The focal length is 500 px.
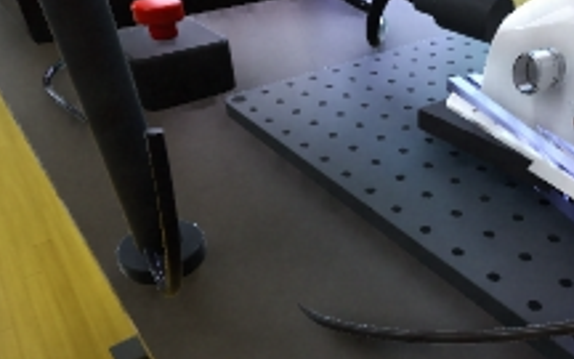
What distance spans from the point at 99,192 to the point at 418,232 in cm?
22.0

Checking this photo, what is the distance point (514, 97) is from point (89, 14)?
0.241m

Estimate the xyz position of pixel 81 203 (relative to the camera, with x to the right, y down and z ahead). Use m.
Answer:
(-0.133, 0.020, 0.355)

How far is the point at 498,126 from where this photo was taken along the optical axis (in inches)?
12.32

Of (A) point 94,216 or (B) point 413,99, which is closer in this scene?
(A) point 94,216

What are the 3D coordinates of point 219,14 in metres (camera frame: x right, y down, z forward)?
(-0.080, -0.207, 0.717)

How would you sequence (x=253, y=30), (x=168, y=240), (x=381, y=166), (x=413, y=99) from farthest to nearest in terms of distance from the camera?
(x=253, y=30)
(x=413, y=99)
(x=381, y=166)
(x=168, y=240)

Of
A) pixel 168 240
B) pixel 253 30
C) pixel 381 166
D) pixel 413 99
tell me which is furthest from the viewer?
pixel 253 30

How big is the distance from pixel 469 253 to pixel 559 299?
2.03 inches

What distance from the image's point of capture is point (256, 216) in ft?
1.065

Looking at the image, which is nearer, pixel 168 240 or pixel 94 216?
pixel 168 240

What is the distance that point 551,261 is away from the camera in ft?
0.799

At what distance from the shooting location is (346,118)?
40.5 centimetres

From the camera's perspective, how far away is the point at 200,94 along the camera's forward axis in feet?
1.579

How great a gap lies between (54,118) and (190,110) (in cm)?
11.4

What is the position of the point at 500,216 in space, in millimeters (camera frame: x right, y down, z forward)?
(128, 22, 280)

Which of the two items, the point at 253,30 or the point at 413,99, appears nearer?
the point at 413,99

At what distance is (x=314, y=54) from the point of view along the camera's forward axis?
0.570m

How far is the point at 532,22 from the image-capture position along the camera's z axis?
0.291 meters

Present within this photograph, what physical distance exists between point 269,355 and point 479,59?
0.387m

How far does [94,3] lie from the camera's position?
224 millimetres

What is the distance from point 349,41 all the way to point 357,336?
0.437 meters

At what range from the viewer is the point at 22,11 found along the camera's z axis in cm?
62.7
